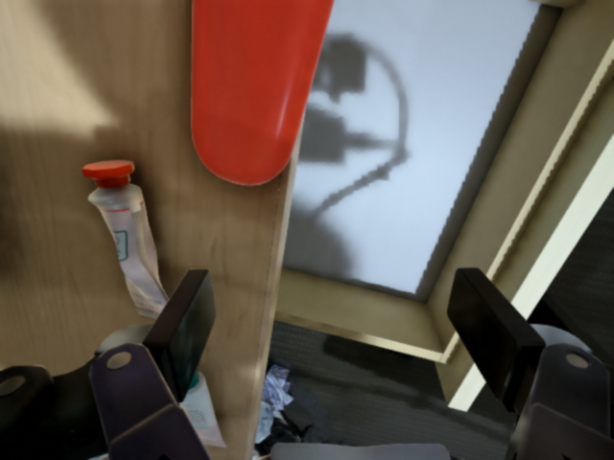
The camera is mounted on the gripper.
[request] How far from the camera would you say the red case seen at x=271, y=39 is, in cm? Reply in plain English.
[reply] Seen from the camera, the red case seen at x=271, y=39 lies at a depth of 9.2 cm.
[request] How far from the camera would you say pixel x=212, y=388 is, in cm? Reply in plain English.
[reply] Seen from the camera, pixel x=212, y=388 lies at a depth of 18.5 cm.
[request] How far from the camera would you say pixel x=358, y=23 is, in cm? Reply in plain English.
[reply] Seen from the camera, pixel x=358, y=23 lies at a depth of 28.0 cm.
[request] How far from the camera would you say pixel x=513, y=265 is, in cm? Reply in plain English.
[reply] Seen from the camera, pixel x=513, y=265 lies at a depth of 25.9 cm.
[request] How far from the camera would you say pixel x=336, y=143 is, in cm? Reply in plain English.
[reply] Seen from the camera, pixel x=336, y=143 lies at a depth of 32.4 cm.
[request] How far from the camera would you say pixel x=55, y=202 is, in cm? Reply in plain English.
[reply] Seen from the camera, pixel x=55, y=202 lies at a depth of 14.5 cm.
